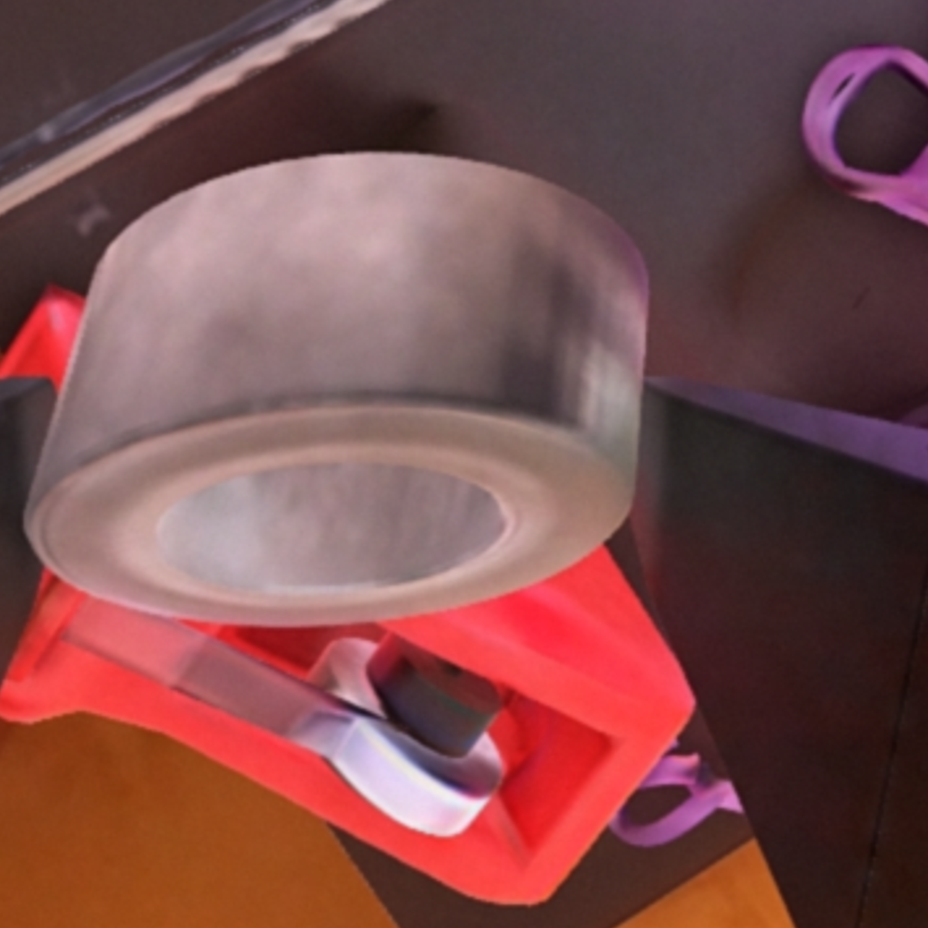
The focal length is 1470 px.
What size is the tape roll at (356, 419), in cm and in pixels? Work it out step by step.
Actual span ≈ 4.3 cm
Edge pixels: (65, 370), (639, 411)
Apparent span = √((639 − 65)² + (411 − 370)²) = 575 px
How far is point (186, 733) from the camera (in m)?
0.28
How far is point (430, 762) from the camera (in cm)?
27.5
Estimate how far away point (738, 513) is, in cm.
10.0
